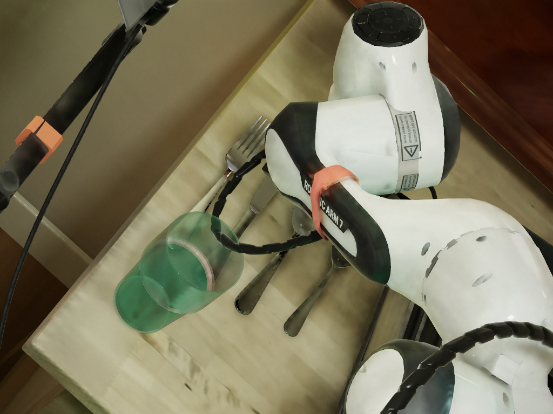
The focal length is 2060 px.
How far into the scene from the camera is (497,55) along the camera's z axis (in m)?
2.300

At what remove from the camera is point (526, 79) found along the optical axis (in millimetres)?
2308

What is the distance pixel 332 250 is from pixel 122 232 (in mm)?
254

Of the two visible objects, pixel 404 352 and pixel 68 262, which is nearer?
pixel 404 352

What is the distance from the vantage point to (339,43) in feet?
6.529

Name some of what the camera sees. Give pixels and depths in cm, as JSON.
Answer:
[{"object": "teal plastic cup", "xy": [170, 285], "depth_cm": 199.6}, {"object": "teaspoon", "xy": [291, 326], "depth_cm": 219.6}, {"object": "fork", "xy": [234, 156], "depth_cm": 225.3}, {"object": "spoon", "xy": [251, 296], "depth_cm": 218.5}]

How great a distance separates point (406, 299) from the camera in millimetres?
2147

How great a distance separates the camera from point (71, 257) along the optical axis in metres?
3.124

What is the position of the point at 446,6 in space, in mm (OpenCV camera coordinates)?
(189, -224, 2292)

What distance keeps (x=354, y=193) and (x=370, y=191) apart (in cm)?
11.7

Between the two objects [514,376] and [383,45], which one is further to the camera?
[383,45]

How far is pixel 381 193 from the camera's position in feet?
6.447

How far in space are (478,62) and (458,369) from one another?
2.346 ft

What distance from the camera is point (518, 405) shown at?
1.651m

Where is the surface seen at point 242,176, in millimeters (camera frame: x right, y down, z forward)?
(-35, -32, 2103)

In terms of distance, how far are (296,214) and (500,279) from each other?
2.000ft

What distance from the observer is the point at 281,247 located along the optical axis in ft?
6.425

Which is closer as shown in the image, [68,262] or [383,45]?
[383,45]
